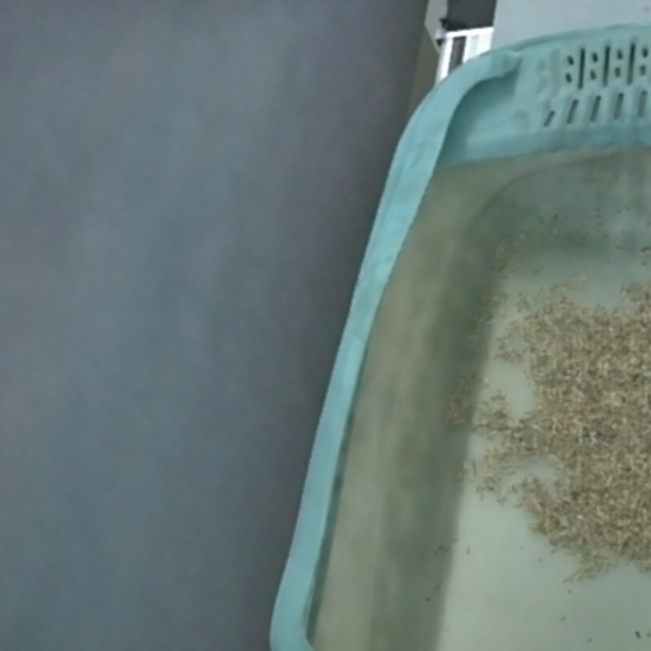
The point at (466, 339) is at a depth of thirty-two inches.
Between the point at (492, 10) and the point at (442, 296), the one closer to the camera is the point at (442, 296).
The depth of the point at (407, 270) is thirty-one inches.
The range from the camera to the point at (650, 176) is thirty-two inches.
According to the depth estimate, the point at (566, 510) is twenty-nine inches from the camera.
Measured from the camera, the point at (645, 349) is thirty inches away.
